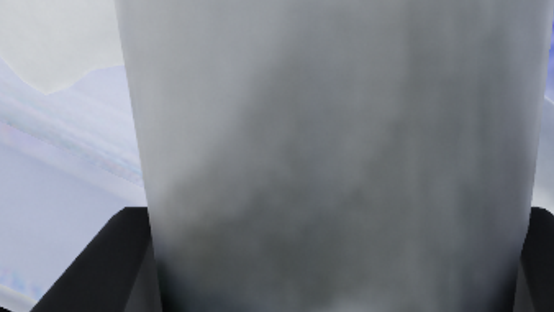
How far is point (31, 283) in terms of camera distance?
10.11 inches

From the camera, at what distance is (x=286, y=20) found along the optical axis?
0.060 meters

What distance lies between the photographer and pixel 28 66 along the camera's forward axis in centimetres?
19.2

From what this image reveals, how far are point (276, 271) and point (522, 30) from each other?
21 millimetres

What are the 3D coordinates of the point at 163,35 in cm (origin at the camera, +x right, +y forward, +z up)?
(-0.6, 6.5, 0.6)

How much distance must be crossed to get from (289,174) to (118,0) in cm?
1.3

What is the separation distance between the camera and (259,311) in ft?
0.249

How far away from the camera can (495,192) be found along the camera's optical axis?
6.7 cm

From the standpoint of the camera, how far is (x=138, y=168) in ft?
0.859

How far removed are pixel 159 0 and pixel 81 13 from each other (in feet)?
0.372

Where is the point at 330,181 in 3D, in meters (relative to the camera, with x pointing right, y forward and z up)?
(0.003, 0.066, -0.001)

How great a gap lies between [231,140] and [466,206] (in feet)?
0.043

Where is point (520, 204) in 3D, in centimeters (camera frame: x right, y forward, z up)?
(1.4, 7.2, -0.3)

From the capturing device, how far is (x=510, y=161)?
0.067 m

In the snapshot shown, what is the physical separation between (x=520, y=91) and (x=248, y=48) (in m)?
0.015

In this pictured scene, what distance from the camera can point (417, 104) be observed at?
0.201ft

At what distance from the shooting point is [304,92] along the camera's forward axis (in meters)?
0.063
